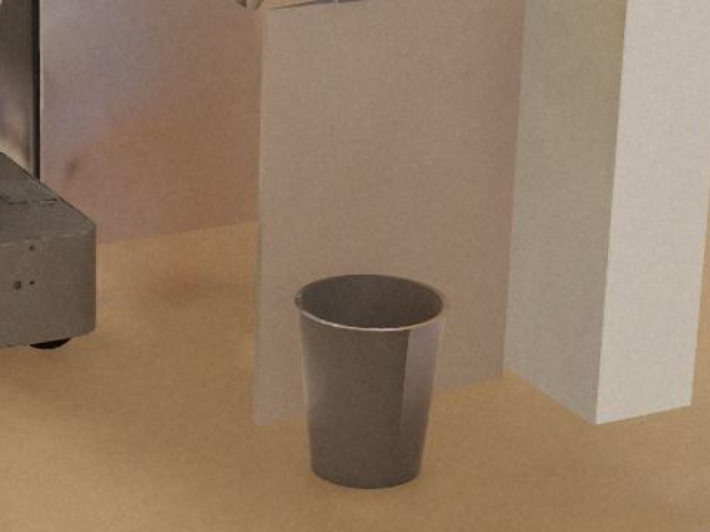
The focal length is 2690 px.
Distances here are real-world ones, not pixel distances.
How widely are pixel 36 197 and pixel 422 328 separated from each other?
934 millimetres

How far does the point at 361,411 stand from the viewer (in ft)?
13.637

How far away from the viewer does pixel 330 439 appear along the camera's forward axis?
420.0cm

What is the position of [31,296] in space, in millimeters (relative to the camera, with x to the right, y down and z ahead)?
(-548, 51, 4567)

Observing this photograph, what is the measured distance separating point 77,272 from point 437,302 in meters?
0.699

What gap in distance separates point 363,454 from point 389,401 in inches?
3.97

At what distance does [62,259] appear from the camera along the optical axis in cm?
457.3

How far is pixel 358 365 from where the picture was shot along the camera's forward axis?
4123mm

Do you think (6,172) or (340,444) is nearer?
(340,444)

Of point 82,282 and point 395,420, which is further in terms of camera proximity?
point 82,282

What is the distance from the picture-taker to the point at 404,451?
13.813 feet

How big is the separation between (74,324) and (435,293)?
2.356 ft

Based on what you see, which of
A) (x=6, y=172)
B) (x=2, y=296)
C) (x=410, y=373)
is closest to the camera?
(x=410, y=373)

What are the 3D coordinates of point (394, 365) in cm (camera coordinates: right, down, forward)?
(6.0, 15.3, 412.7)

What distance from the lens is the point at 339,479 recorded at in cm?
422.1

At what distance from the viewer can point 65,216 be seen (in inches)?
183.22

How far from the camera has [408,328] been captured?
4.103 metres
